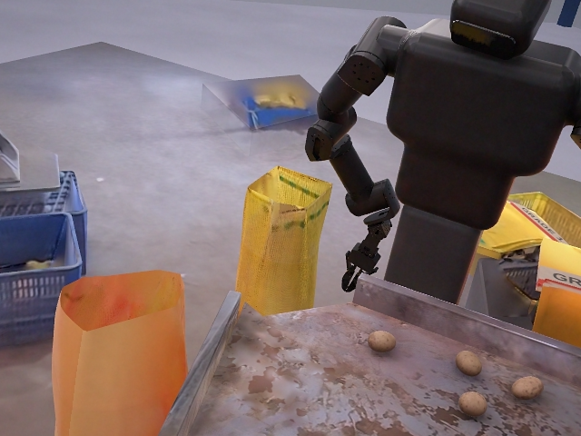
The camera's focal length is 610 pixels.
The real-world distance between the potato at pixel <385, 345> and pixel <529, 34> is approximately 0.59 metres.
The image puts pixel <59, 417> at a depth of 1.20 metres.
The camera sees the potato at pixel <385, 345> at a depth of 1.05 metres.
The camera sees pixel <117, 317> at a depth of 1.38 metres.
